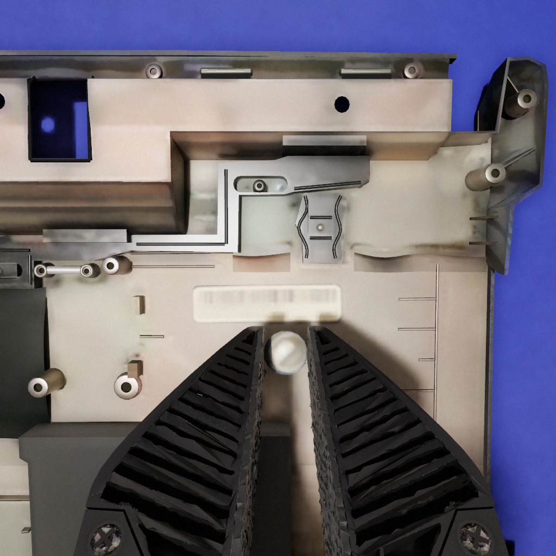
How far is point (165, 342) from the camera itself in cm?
15.8

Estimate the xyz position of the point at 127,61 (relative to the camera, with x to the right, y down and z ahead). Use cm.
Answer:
(-4.5, -6.5, 13.5)

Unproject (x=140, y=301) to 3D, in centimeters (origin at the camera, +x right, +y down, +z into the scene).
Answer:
(-4.7, 0.8, 15.4)

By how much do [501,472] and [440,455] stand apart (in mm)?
101

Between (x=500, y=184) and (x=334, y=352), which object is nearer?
(x=334, y=352)

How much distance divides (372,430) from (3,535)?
150mm

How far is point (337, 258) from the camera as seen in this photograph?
153 mm

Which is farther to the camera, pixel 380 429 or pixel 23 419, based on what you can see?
pixel 23 419

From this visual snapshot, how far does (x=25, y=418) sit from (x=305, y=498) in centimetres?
10.2

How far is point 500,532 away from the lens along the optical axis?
7.2 centimetres

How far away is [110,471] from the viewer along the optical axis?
8.0 centimetres

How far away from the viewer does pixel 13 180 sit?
135 mm

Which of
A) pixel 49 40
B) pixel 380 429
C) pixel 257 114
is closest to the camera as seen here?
pixel 380 429

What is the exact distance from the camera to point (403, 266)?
156 millimetres

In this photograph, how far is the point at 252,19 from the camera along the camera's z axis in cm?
15.7

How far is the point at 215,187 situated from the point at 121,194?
0.032 metres

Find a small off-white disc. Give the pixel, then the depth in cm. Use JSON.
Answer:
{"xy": [285, 352], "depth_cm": 11.8}

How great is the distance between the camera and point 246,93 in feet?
0.437
